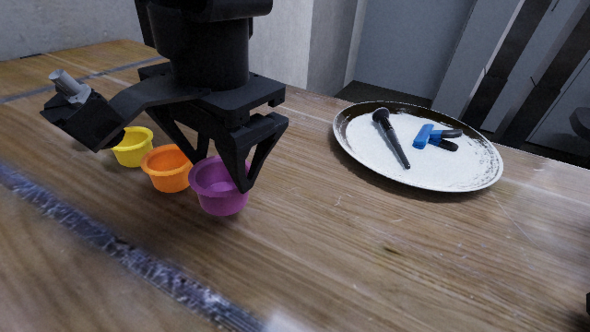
Point 472,148 and point 74,221: which is further from the camera? Reply in plain English. -> point 472,148
Point 520,302 and the black makeup brush near 378,113: which is further from the camera? Reply in plain English. -> the black makeup brush near 378,113
Point 436,251 and point 374,190: which is further from the camera? Reply in plain English. -> point 374,190
Point 26,126 and point 581,237: which is further from the camera? Reply in plain English. -> point 26,126
Find the real distance, not the image one, between the black makeup brush near 378,113 and point 374,190. Reply in plain English. -> Just about 7.0 inches.
So how far is point 472,148 from point 581,237? Reply in plain English. -> Approximately 7.0 inches.
Judging from the image, how far is point 26,126 from point 520,302? Reply in plain English. -> ~26.5 inches
